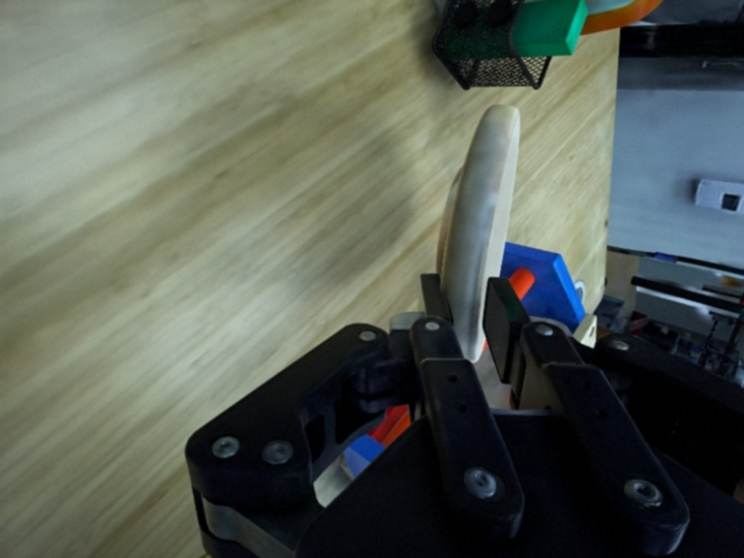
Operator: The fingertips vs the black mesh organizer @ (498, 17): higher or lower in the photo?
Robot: lower
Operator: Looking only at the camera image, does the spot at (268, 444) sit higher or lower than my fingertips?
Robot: lower
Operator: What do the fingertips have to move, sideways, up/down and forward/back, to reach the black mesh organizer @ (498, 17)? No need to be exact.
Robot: right 0.04 m; up 0.11 m; forward 0.18 m
